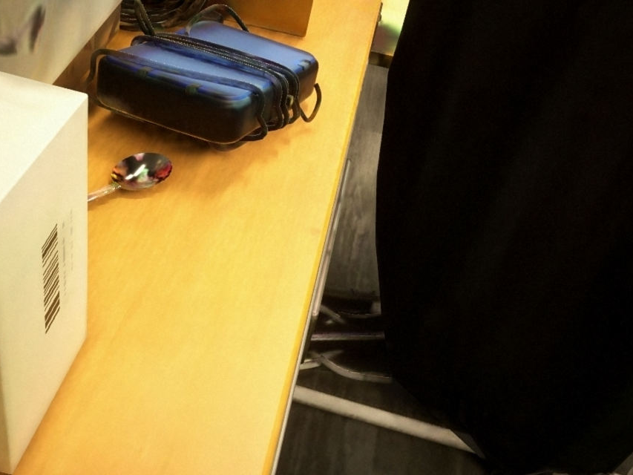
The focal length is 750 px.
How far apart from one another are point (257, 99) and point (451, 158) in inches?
34.03

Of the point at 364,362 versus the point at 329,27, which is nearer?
the point at 329,27

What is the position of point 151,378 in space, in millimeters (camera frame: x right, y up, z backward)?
(-71, -61, -321)

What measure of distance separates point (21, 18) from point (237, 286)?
0.16m

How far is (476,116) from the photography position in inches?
46.29

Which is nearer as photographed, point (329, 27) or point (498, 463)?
point (329, 27)

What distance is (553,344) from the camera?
142.3cm

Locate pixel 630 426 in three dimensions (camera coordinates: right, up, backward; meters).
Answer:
(0.608, -0.366, -1.461)

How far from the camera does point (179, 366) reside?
1.081 ft

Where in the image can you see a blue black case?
[224, 79]

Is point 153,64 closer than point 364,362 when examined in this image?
Yes

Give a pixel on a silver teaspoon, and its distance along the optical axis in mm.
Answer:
(143, 172), 430 mm

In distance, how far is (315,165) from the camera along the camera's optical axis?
0.47m

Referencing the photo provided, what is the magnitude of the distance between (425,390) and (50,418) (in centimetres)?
134.2

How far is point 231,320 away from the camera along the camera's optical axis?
357mm

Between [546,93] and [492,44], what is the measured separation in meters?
0.11

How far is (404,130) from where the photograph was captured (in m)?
1.22

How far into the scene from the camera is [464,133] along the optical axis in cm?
121.0

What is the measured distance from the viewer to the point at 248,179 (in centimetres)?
44.8
